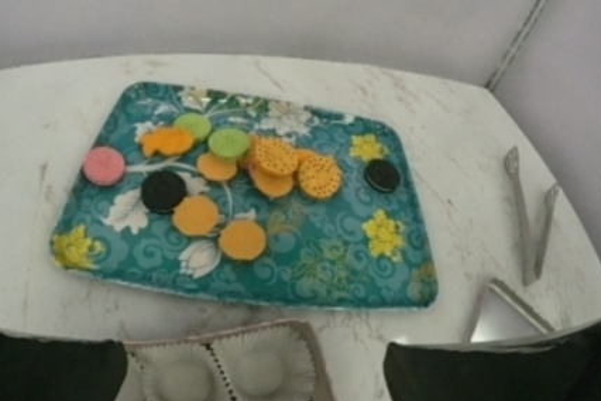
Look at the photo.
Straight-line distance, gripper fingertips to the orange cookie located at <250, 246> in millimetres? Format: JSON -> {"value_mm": 196}
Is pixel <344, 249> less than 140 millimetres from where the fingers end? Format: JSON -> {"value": false}
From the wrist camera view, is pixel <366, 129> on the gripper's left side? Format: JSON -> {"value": false}
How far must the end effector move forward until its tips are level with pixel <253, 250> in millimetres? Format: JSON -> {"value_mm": 183}
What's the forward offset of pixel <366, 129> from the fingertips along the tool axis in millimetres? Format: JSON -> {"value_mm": 366}
